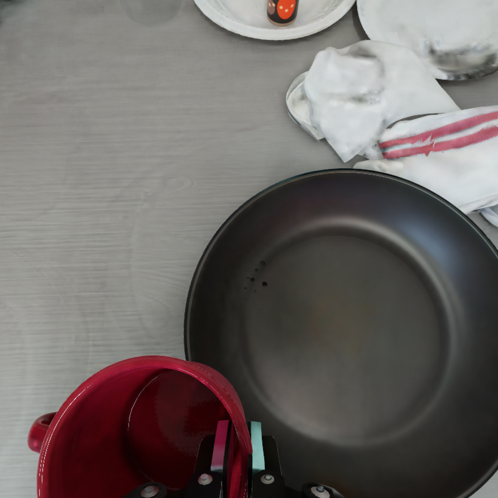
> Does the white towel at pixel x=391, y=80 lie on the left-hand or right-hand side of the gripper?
right
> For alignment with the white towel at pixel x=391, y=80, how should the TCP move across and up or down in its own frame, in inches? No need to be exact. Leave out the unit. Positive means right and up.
[6, 11]
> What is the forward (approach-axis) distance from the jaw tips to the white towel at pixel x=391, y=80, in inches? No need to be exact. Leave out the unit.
9
